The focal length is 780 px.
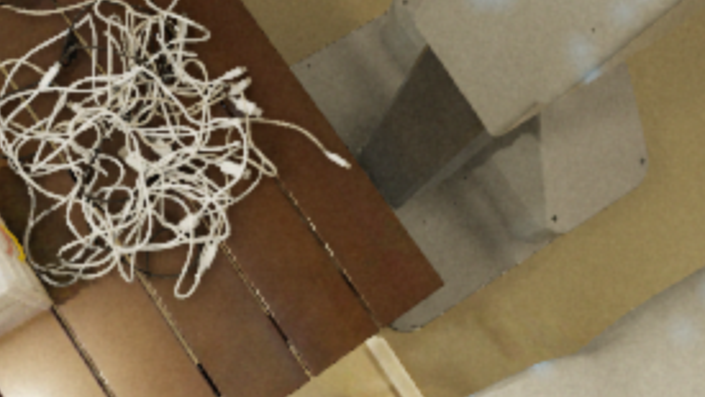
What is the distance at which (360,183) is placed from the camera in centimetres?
81.1

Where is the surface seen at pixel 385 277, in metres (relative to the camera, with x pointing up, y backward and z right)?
(-0.081, -0.793, 0.032)

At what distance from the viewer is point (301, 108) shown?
2.683ft

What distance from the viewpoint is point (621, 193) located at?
1.30 meters

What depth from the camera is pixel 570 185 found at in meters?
1.24

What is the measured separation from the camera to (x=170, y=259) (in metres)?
0.76

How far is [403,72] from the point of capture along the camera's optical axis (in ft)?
4.57

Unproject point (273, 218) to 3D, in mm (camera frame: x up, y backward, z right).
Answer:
(-22, -787, -83)

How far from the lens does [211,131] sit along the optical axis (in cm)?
79.6

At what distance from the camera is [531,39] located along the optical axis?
70.2cm

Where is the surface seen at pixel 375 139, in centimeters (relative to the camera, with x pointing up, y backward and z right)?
(9.2, -123.9, 3.3)

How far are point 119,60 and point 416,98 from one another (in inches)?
15.56

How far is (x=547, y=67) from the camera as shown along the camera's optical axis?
2.312 ft
